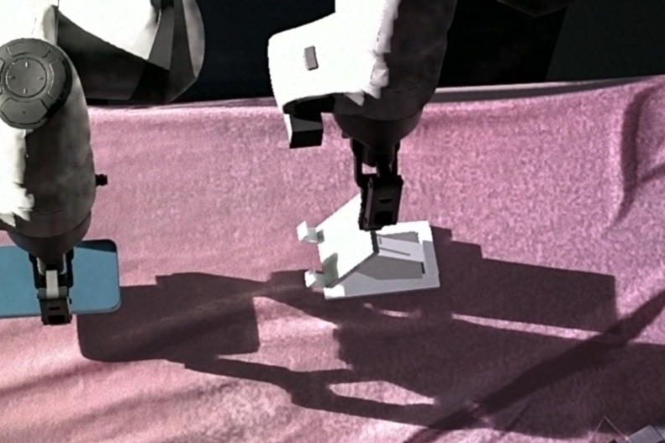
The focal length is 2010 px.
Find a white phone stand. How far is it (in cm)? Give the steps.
Location: (374, 261)
Edges: (319, 250), (431, 237)
Size in pixels = √((431 − 319)² + (250 − 237)²) = 113 px
Physical size ≈ 10.5 cm
Distance from the camera = focal length × physical size ÷ size in pixels = 2010 × 10.5 ÷ 113 = 186.8 cm
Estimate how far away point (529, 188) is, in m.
1.901
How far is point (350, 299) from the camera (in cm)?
185.6
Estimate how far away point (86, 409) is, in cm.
182.0
